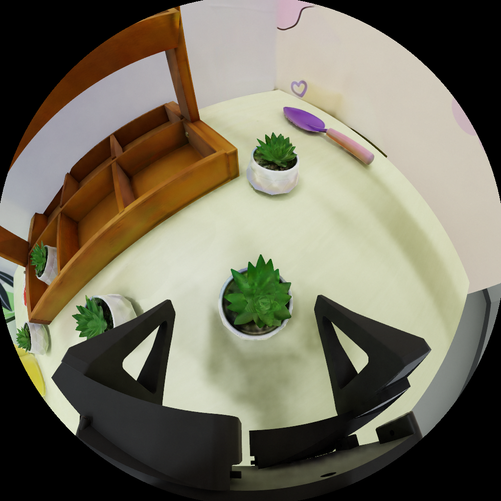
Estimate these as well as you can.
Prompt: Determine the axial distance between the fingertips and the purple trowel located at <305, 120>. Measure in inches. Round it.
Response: Only counting the approach direction, the purple trowel located at <305, 120> is forward of the fingertip plane by 11 inches.

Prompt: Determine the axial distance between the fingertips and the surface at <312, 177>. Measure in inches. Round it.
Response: Only counting the approach direction, the surface at <312, 177> is forward of the fingertip plane by 6 inches.

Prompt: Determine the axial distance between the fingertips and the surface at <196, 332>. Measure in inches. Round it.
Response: Only counting the approach direction, the surface at <196, 332> is forward of the fingertip plane by 1 inch.

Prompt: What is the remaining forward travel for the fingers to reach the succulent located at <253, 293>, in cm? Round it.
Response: Only counting the approach direction, the succulent located at <253, 293> is forward of the fingertip plane by 1 centimeter.

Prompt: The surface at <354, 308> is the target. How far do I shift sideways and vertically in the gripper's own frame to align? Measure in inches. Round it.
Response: To line the gripper up with the surface at <354, 308> in its own frame, it should move 5 inches right and 2 inches down.

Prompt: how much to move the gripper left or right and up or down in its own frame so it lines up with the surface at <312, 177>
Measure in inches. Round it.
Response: To line the gripper up with the surface at <312, 177> in its own frame, it should move 4 inches right and 3 inches up.

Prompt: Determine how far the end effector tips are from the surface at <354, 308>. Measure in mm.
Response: The separation between the fingertips and the surface at <354, 308> measures 131 millimeters.

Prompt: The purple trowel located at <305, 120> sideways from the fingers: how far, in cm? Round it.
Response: Relative to the jaws, the side-to-side position of the purple trowel located at <305, 120> is 12 centimeters right.

